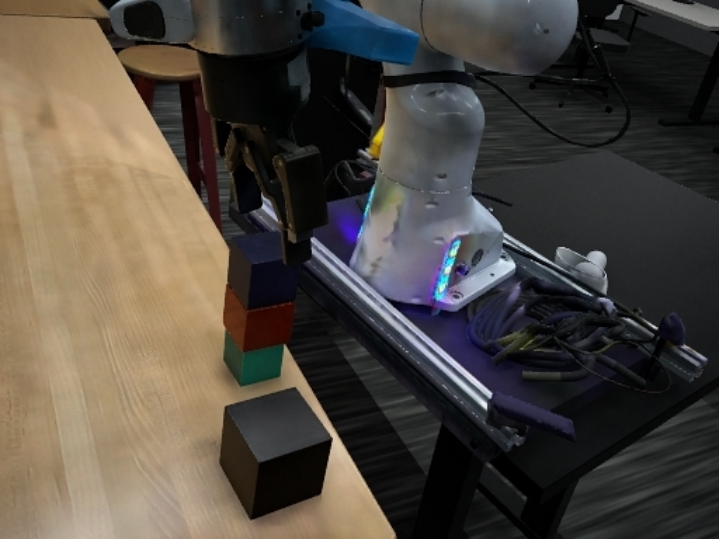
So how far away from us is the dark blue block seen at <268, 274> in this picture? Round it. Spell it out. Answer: Sixty-five centimetres.
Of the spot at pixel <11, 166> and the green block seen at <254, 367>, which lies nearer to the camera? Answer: The green block seen at <254, 367>.
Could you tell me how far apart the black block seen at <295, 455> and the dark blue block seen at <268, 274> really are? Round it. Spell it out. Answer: Seventeen centimetres.
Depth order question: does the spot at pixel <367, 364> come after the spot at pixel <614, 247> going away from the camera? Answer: Yes.
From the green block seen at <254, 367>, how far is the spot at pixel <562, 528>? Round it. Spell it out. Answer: One hundred forty-eight centimetres.
